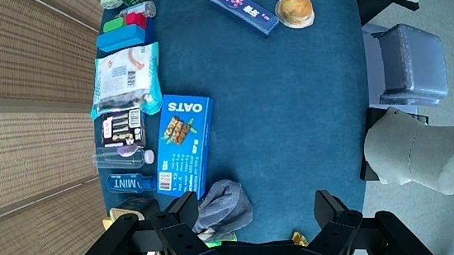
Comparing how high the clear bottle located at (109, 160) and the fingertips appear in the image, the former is higher.
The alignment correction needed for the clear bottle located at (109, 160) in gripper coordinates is 33.2 centimetres to the left and 3.3 centimetres down.
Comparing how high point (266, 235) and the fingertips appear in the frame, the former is lower.
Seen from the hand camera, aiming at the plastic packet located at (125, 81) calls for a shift up.
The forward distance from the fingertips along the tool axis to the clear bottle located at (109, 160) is 23.8 centimetres.
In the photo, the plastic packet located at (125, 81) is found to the left of the gripper.
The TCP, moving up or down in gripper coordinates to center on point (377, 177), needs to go 8.2 centimetres down.
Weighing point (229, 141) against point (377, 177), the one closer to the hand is point (229, 141).
